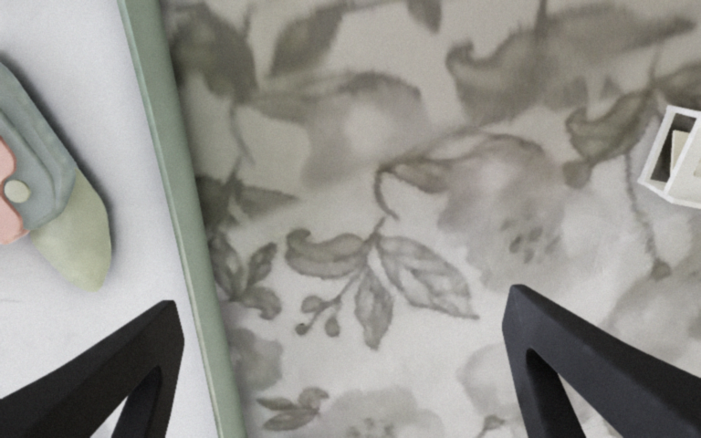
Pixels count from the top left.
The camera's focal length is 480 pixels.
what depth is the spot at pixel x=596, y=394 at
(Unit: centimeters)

7.6 centimeters

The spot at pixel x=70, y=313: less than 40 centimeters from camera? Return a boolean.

true

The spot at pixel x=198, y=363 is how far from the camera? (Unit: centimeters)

21.4 centimeters

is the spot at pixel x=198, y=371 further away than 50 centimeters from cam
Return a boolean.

false

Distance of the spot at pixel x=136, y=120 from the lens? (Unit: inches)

7.2 inches

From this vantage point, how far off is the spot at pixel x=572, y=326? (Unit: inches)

3.4 inches

